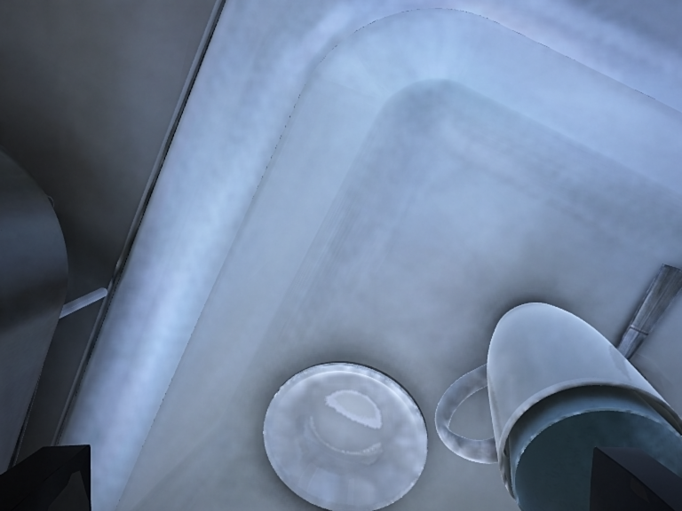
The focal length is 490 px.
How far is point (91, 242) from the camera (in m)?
0.246
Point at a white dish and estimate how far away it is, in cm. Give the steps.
Location: (370, 460)
Edges: (263, 436), (427, 436)
Apparent span = 427 - 263 = 164 px
Actual span: about 13.7 cm
Depth = focal length * actual span / apparent span = 490 * 13.7 / 164 = 40.9 cm
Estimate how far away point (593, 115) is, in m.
0.241
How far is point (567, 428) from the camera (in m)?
0.338
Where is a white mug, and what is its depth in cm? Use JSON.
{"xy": [530, 369], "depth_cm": 28.3}
